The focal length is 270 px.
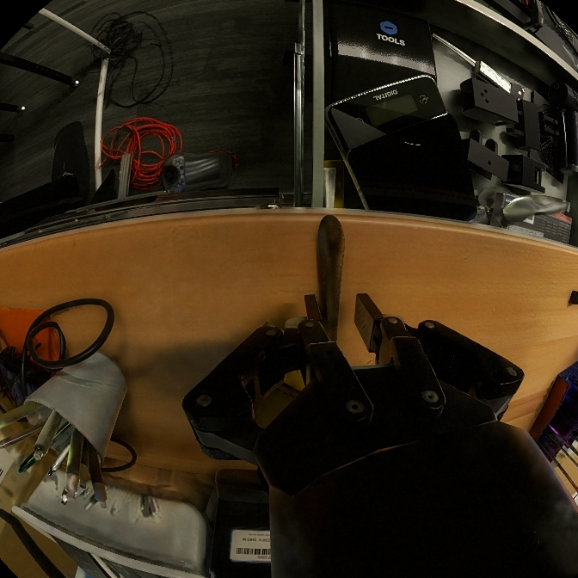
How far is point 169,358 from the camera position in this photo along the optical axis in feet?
0.662

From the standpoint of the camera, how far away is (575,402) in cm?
21.7

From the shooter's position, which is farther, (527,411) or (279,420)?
(527,411)

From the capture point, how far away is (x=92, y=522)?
151mm

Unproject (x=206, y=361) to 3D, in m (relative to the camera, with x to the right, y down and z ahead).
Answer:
(-0.066, 0.058, 0.204)

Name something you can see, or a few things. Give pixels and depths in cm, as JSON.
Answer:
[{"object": "black cable", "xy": [52, 366], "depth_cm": 12.8}, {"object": "black digital scale", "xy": [409, 137], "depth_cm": 23.6}, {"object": "metal spoon", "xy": [334, 250], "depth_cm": 17.2}]

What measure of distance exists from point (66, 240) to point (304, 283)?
0.193m

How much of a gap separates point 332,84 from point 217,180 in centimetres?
80.3

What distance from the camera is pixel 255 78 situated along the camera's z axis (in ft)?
2.803

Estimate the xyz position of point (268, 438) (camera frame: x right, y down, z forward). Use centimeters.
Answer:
(-0.6, 4.2, 6.7)

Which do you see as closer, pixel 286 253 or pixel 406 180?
pixel 286 253

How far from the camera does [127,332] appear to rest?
0.630 feet

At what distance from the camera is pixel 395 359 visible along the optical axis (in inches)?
3.73

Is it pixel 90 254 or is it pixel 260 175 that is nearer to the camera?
pixel 90 254

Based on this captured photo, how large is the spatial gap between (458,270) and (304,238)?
0.410ft

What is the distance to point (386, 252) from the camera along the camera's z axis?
176 mm

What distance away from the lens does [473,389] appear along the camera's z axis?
0.286 feet

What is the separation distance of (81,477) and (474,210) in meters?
0.469
